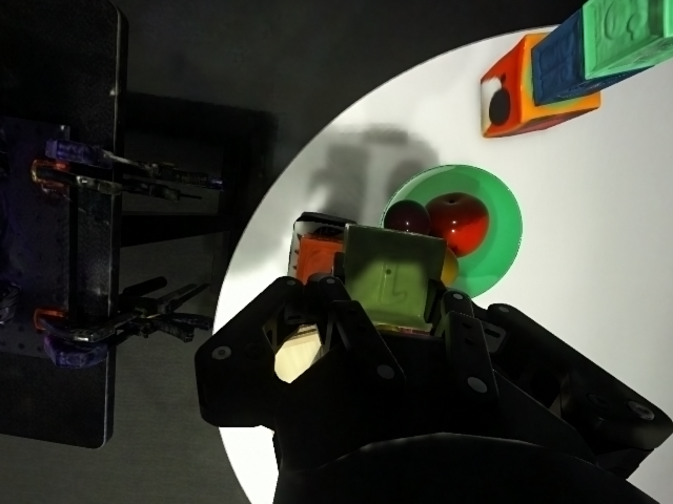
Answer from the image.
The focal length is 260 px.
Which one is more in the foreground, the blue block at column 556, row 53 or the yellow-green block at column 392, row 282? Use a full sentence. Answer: Between the blue block at column 556, row 53 and the yellow-green block at column 392, row 282, the one that comes first in depth is the yellow-green block.
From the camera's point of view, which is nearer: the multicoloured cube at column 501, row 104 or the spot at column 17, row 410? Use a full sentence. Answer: Weighing the multicoloured cube at column 501, row 104 against the spot at column 17, row 410 for camera distance, the nearer is the multicoloured cube at column 501, row 104.
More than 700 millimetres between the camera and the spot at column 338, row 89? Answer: Yep
